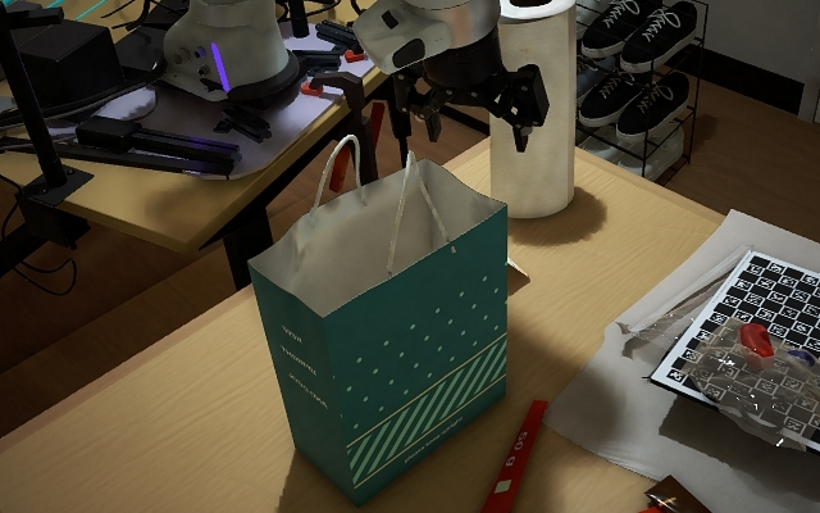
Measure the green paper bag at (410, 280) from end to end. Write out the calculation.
Actual size ≈ 29.3 cm
Opposite edges: (285, 410), (490, 198)
Size in pixels = √((490 - 285)² + (410 - 198)²) = 295 px
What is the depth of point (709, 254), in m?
1.213
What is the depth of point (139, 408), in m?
1.100
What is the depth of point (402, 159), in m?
1.753
